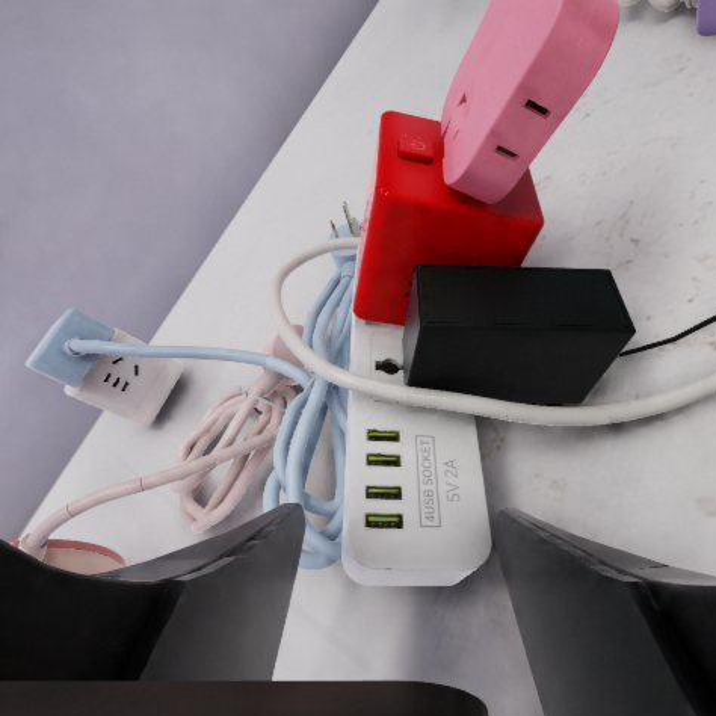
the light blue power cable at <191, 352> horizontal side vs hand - Left
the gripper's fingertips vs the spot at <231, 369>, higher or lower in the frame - Lower
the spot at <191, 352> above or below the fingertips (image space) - Above
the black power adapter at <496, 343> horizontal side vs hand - Right
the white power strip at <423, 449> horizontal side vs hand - Right
